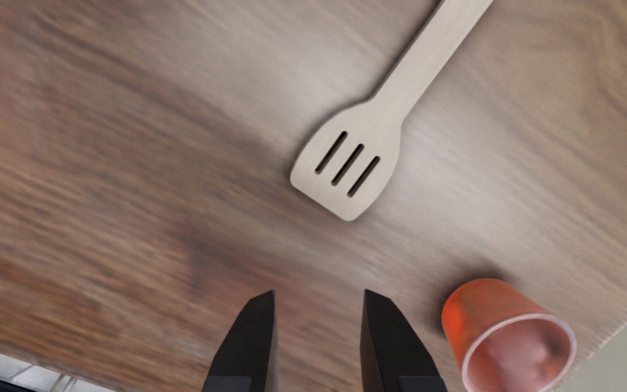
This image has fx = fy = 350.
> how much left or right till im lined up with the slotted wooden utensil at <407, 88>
Right by 39 millimetres
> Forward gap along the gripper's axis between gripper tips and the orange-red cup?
63 millimetres
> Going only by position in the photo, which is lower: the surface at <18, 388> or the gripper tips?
The surface at <18, 388>
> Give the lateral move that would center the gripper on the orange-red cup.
Right by 108 millimetres
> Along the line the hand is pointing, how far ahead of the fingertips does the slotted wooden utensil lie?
67 millimetres
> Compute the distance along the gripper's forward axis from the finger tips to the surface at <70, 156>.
63 millimetres
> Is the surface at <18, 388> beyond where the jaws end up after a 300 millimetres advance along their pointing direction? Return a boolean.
False
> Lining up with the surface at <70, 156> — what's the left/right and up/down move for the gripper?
Left by 116 millimetres, up by 39 millimetres
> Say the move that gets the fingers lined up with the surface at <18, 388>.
Left by 292 millimetres, down by 222 millimetres
